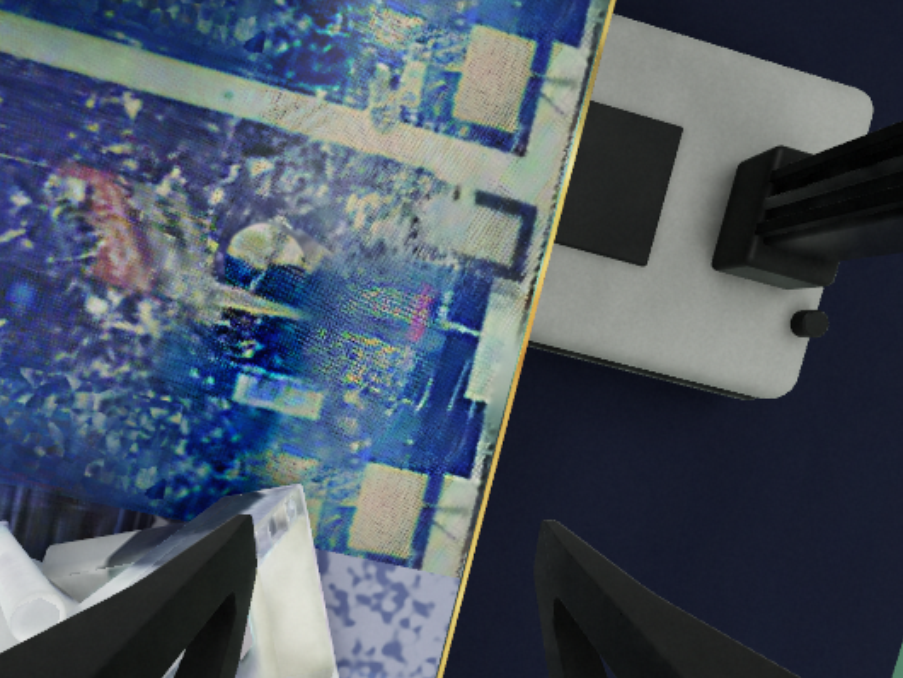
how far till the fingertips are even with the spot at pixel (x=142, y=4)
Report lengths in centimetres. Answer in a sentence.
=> The along-axis distance from the fingertips to the spot at pixel (x=142, y=4) works out to 19.5 cm.
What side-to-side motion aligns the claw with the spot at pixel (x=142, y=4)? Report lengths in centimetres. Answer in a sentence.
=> Lining my fingers up with the spot at pixel (x=142, y=4) takes a sideways move of 10.8 cm to the left.
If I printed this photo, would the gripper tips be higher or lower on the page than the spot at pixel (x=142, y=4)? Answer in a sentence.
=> The gripper tips are lower in the photo.
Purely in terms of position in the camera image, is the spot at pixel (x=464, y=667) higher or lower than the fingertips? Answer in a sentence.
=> In the camera image, the spot at pixel (x=464, y=667) appears lower than the fingertips.
